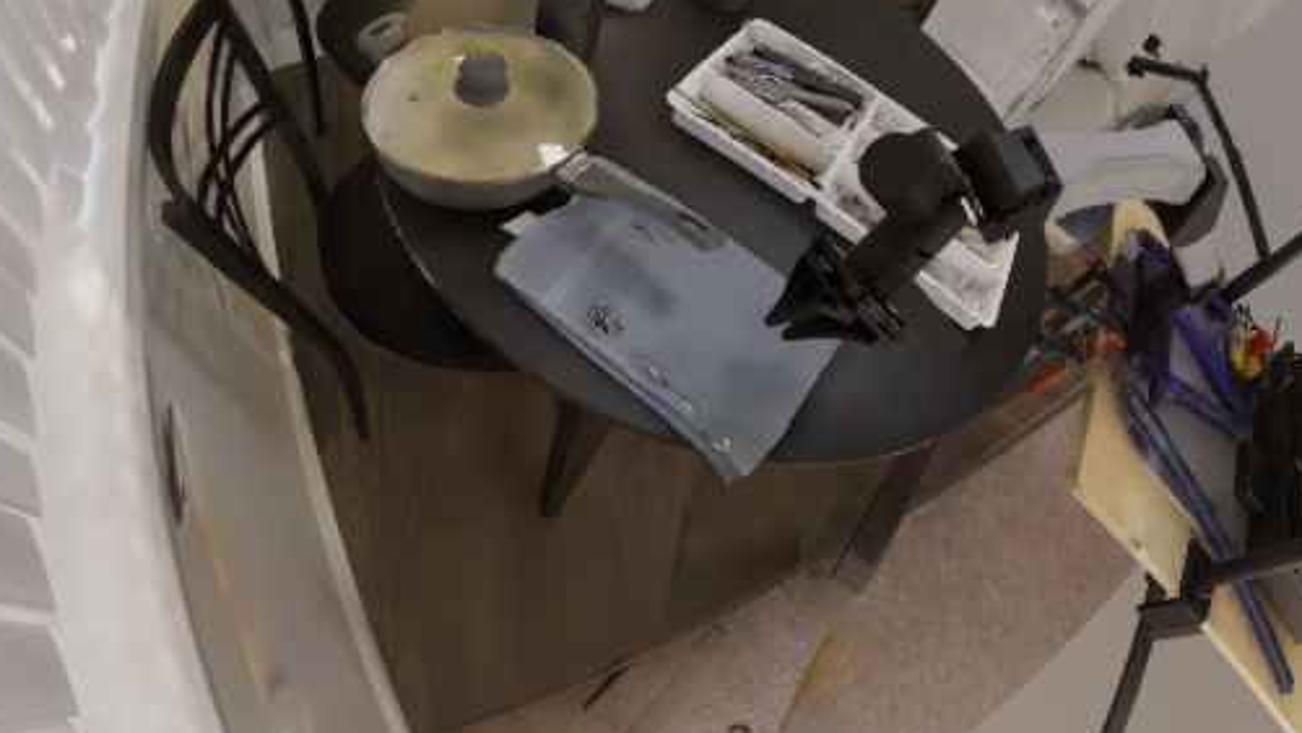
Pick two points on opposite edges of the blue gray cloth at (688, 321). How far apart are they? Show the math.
Physical span ≈ 33.6 cm
Edge pixels: (558, 208), (794, 413)
Span in the image = √((794 - 558)² + (413 - 208)²) = 313 px
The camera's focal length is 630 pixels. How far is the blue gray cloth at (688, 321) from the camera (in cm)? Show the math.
Distance from the camera = focal length · physical span / span in the image = 630 · 33.6 / 313 = 67.6 cm
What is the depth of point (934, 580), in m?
1.318
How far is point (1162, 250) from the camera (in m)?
0.735
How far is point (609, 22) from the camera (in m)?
0.867
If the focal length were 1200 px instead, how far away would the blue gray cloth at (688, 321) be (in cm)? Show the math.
Distance from the camera = focal length · physical span / span in the image = 1200 · 33.6 / 313 = 128.8 cm
